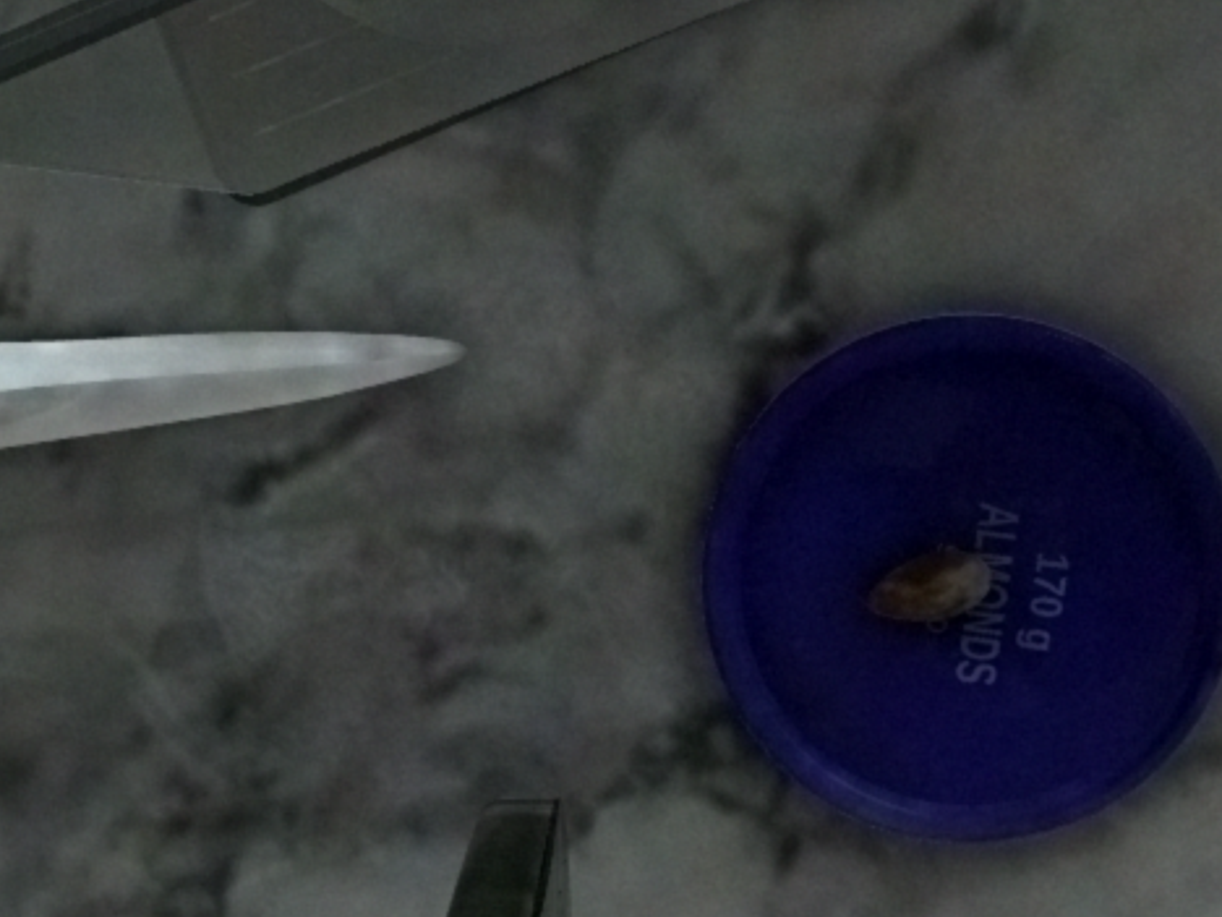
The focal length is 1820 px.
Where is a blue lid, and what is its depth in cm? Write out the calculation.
Position in the image: (1011, 482)
Endpoints: (971, 313), (971, 843)
Apparent size = 843 - 313 = 530 px
Real size ≈ 8.7 cm
Distance = focal length × real size / apparent size = 1820 × 8.7 / 530 = 29.9 cm
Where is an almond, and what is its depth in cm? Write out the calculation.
Position in the image: (933, 586)
Endpoints: (864, 603), (989, 572)
Apparent size = √((989 - 864)² + (603 - 572)²) = 129 px
Real size ≈ 2.1 cm
Distance = focal length × real size / apparent size = 1820 × 2.1 / 129 = 29.6 cm
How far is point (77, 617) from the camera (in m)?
0.32
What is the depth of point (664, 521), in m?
0.31
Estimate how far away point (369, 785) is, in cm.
31.9
